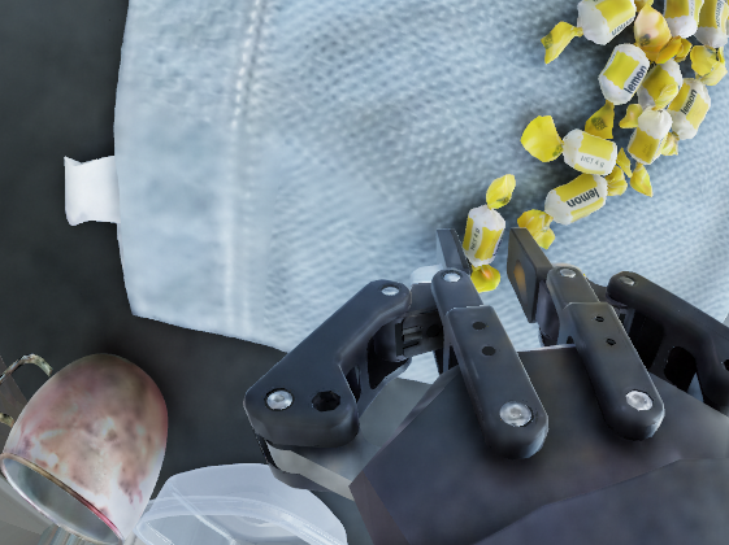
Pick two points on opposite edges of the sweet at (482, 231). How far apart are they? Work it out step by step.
True span ≈ 1.5 cm
Endpoints: (465, 229), (502, 234)
Span in pixels = √((502 - 465)² + (234 - 229)²) = 37 px
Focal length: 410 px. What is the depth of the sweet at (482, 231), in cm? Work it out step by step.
Distance from the camera = focal length × true span / span in pixels = 410 × 1.5 / 37 = 16.6 cm
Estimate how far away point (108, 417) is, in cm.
16.6
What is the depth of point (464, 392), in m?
0.082
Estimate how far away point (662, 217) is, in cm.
16.6
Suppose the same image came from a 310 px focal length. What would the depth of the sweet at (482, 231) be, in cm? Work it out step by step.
Distance from the camera = focal length × true span / span in pixels = 310 × 1.5 / 37 = 12.6 cm
